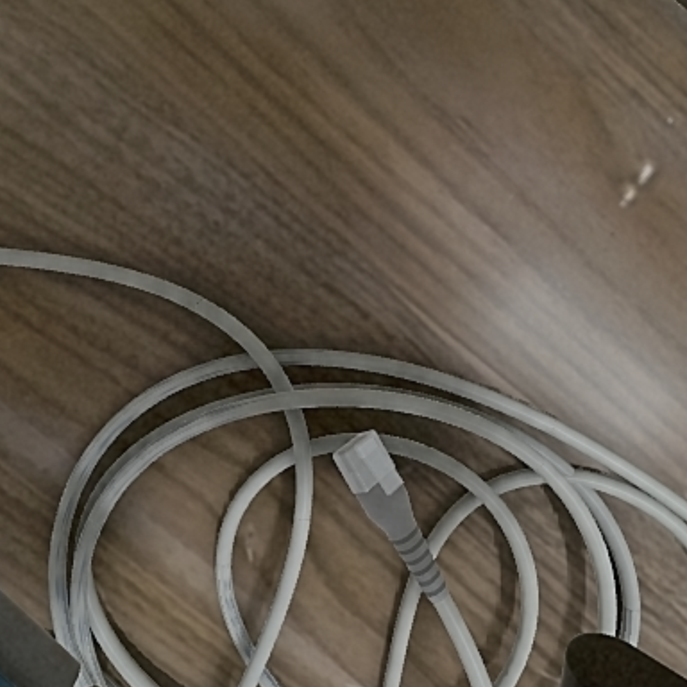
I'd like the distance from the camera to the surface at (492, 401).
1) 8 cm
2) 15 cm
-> 2)
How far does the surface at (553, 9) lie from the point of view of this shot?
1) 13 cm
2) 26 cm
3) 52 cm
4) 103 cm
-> 1)
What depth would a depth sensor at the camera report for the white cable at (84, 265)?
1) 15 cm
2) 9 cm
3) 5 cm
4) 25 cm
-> 1)
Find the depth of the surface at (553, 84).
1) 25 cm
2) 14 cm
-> 2)
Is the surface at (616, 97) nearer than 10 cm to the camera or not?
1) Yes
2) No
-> 2)
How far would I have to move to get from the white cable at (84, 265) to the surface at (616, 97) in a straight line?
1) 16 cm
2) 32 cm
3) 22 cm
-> 1)
